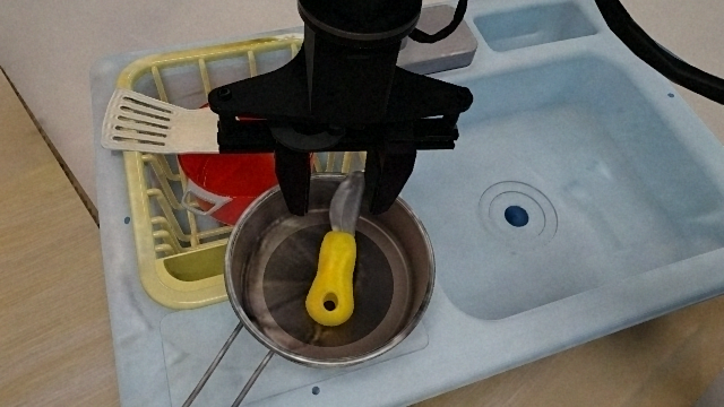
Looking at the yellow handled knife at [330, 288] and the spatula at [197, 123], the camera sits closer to the yellow handled knife.
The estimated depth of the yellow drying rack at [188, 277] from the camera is 0.307 metres.
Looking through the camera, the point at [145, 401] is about 0.249 metres away.
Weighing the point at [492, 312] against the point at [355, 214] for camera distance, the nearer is the point at [355, 214].
